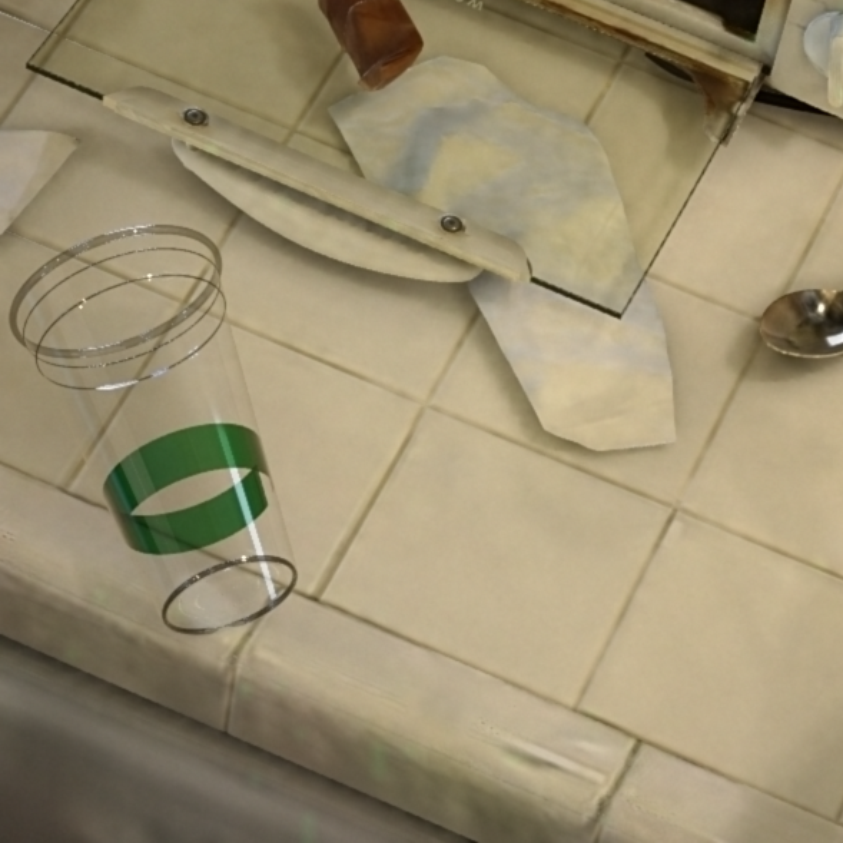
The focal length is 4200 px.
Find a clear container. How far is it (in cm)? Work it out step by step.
Position in the image: (156, 414)
Opposite edges: (101, 235), (198, 635)
Apparent size = √((198 − 101)² + (635 − 235)²) = 412 px
Actual size ≈ 16.2 cm
Distance = focal length × actual size / apparent size = 4200 × 16.2 / 412 = 165.1 cm
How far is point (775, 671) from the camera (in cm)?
167.3
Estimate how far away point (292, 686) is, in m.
1.64
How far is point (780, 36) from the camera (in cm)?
183.3
